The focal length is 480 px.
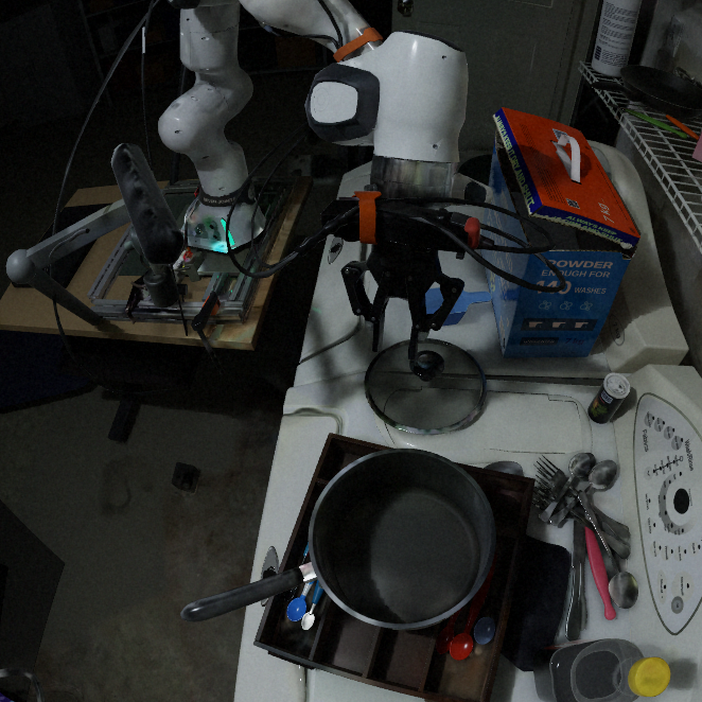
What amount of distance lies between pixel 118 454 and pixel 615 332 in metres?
1.758

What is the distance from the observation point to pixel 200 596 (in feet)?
4.585

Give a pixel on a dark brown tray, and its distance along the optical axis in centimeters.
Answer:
(336,639), 53.5 centimeters

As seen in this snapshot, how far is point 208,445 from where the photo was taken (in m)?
1.720

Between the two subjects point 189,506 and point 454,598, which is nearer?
point 454,598

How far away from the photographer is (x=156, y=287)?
0.452 m

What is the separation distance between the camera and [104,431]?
1.791 meters

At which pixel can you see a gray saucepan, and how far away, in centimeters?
(403, 553), 54.8 centimeters

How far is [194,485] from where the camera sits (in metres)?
1.601

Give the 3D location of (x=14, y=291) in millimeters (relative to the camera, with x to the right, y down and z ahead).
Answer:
(-1032, -178, 1206)

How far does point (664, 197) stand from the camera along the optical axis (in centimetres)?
106.4

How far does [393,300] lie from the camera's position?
0.869 meters

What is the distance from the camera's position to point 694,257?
0.941 meters

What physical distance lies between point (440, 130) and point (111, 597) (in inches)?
68.20

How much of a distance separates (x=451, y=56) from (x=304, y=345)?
625mm

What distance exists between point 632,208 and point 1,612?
2.410 meters

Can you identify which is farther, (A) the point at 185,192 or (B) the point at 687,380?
(A) the point at 185,192

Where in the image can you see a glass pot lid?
[419,385]

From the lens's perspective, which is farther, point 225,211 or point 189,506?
point 189,506

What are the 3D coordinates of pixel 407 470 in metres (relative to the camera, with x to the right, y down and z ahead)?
(0.065, 0.141, 0.548)
